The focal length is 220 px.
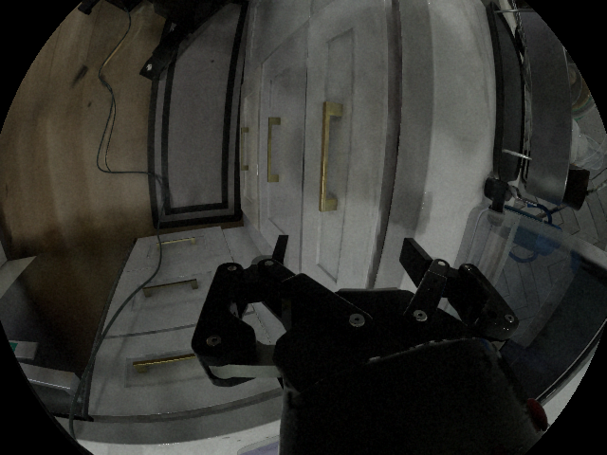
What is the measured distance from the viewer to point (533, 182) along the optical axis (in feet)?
0.577

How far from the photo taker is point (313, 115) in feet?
1.029

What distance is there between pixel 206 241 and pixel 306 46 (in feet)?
2.266

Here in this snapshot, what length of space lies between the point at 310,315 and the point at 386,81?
0.741 ft

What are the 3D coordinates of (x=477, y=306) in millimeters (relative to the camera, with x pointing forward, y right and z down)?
(89, 96, 44)

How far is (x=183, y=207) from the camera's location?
2.912 feet

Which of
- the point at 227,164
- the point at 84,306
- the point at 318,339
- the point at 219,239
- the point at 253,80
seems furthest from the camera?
the point at 227,164

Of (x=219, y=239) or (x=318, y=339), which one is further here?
(x=219, y=239)

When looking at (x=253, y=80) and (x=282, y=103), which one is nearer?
(x=282, y=103)

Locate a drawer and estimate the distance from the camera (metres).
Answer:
[280, 152], 0.469 metres

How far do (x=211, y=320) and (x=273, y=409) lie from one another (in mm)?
272

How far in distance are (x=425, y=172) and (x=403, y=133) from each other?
43 mm

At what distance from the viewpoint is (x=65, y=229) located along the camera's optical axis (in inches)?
23.83

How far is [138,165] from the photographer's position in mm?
731

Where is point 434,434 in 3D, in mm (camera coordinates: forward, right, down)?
(19, 21, 33)

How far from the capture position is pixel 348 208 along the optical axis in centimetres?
28.0

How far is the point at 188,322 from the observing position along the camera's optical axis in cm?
38.6

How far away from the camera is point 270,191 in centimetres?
55.8
